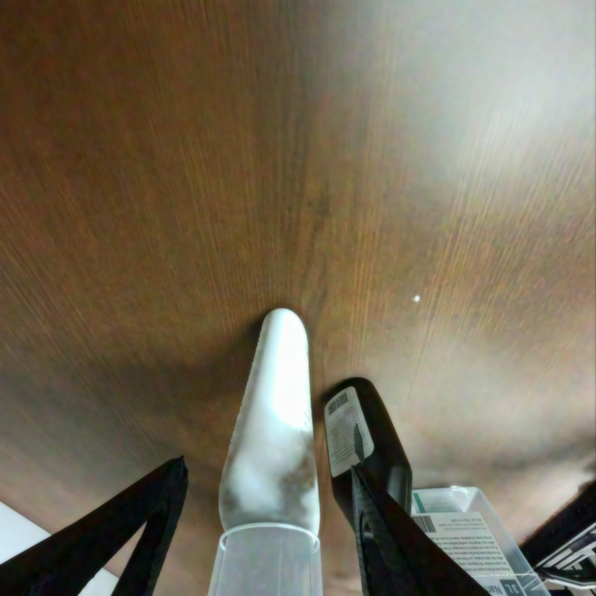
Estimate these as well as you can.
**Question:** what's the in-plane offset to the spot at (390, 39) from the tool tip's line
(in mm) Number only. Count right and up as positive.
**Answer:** [+49, +170]

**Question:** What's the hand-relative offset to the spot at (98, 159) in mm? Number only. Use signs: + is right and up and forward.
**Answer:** [-88, +131, +42]

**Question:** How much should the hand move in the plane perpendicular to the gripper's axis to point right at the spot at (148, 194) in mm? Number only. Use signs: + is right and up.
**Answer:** [-69, +116]

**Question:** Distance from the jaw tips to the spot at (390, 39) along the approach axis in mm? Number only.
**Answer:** 29

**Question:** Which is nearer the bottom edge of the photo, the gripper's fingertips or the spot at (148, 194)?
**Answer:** the gripper's fingertips

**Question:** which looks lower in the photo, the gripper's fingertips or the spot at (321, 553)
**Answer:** the spot at (321, 553)

